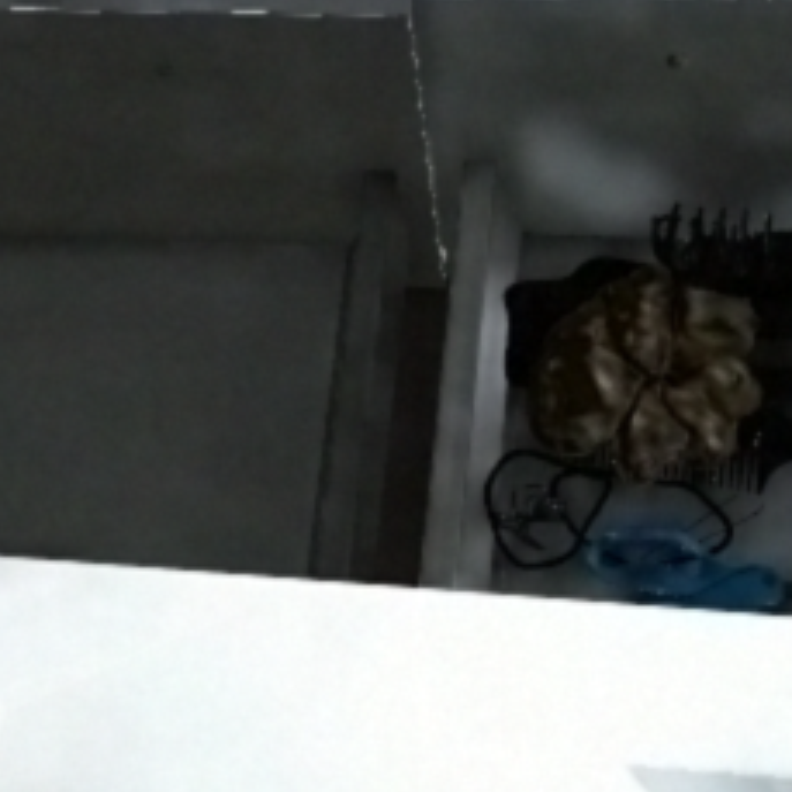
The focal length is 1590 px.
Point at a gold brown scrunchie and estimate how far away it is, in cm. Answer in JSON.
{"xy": [600, 389], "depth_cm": 73.9}
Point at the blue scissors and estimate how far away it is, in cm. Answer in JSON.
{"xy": [745, 593], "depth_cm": 74.8}
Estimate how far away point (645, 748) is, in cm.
47.7
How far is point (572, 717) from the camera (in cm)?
48.3
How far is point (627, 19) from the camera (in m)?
0.668
